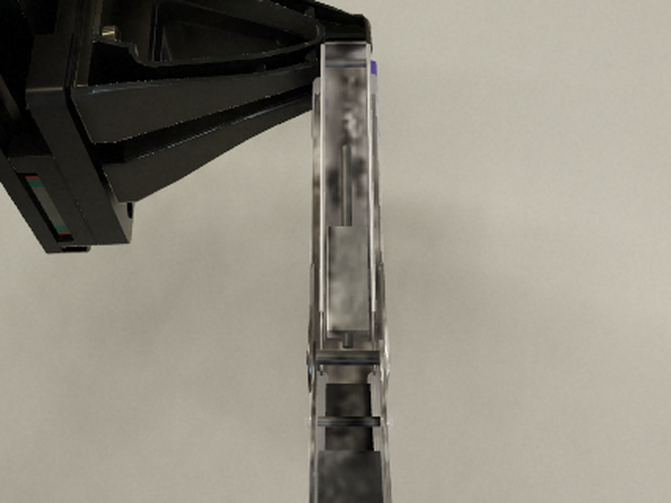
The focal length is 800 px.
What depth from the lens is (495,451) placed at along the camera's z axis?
224mm

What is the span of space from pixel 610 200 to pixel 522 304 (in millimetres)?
39

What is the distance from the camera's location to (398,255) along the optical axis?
0.27m

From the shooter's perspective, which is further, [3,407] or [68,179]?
[3,407]

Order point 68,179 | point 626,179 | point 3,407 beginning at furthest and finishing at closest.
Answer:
point 3,407
point 626,179
point 68,179

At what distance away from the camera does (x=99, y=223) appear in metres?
0.23

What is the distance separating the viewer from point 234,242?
310 mm

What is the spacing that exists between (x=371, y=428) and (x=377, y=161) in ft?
0.23

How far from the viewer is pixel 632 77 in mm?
248

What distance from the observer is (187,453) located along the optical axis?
0.28 meters

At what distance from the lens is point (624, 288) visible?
0.732ft

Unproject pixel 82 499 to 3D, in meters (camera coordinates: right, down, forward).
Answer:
(-0.096, 0.094, 0.299)

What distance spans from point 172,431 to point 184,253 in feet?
0.24

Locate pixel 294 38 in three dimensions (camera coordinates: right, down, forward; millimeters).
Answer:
(-12, -59, 226)

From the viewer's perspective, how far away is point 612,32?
0.26m

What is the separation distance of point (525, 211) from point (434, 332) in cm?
4.7

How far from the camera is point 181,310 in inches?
12.23

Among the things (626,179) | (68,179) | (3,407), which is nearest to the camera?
(68,179)

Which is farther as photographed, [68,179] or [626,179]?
[626,179]

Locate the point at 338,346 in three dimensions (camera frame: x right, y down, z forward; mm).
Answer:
(1, 20, 170)

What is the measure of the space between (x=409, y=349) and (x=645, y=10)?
0.13 m

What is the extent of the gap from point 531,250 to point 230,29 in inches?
4.32
